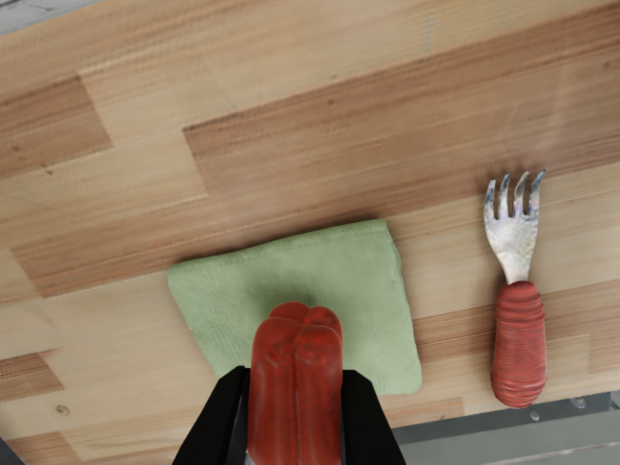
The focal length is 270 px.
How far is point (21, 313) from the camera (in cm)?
14.3
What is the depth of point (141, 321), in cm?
14.3
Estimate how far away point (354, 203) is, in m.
0.121
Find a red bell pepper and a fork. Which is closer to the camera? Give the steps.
Red bell pepper: at (313, 349), depth ≈ 9.1 cm
Fork: at (524, 380), depth ≈ 13.1 cm
Compare the depths: 9.1 < 13.1
Answer: red bell pepper
